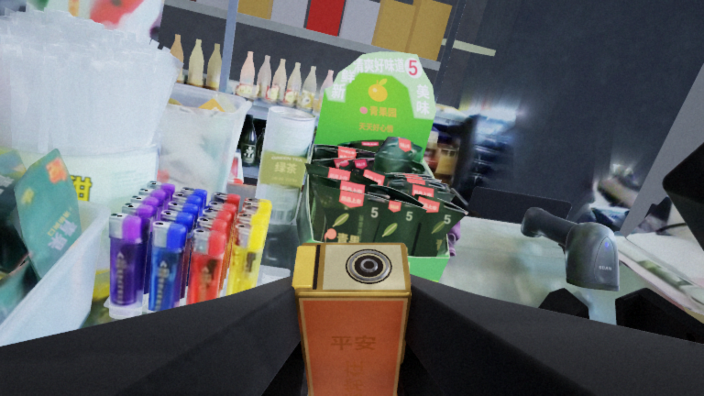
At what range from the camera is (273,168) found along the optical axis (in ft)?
1.585

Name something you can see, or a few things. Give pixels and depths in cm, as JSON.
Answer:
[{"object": "orange rectangular box", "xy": [357, 337], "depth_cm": 6.9}, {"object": "blue lighter", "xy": [173, 237], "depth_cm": 29.2}, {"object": "tall cylindrical container", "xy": [273, 186], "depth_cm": 48.9}, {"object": "purple lighter", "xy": [126, 269], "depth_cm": 29.7}, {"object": "red lighter", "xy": [204, 241], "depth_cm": 29.5}, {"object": "dark grey barcode scanner", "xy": [587, 268], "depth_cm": 52.7}]

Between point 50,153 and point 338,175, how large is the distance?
237 millimetres

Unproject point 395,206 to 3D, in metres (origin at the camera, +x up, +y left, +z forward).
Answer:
(-0.008, -0.040, 0.391)

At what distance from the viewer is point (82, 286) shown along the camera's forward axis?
0.277 metres

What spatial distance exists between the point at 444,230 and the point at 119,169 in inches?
11.40

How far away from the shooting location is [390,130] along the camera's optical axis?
50.4cm

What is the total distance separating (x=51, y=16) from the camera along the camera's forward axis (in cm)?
33.9

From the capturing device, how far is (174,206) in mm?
319

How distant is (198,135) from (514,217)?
1.517m

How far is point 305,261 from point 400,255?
0.015 meters

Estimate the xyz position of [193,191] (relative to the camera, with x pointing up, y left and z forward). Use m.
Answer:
(0.006, 0.130, 0.353)

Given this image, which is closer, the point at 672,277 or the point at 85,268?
the point at 85,268

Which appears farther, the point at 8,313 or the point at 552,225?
the point at 552,225

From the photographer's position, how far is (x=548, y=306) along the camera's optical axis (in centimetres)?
19.9

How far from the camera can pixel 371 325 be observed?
67 millimetres

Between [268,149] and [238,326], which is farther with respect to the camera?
[268,149]

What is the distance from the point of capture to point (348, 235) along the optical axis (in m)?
0.398
